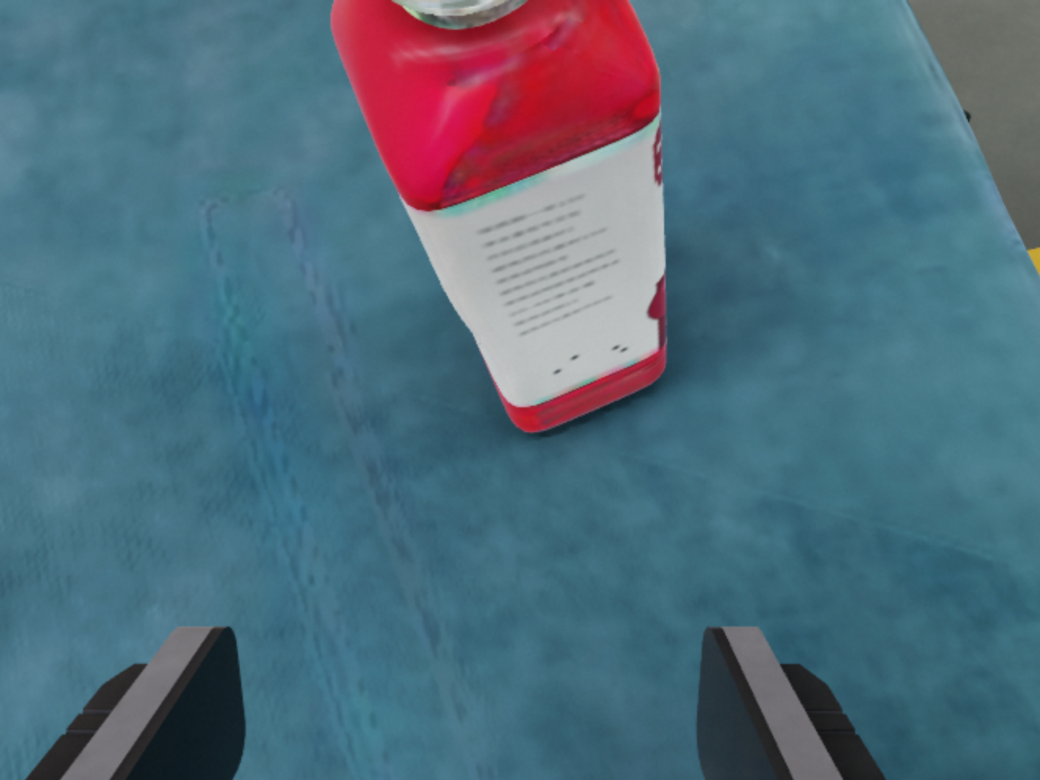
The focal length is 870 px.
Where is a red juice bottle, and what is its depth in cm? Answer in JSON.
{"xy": [512, 133], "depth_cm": 16.9}
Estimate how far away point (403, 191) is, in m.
0.179
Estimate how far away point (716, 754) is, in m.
0.115
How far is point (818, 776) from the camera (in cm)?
8.9
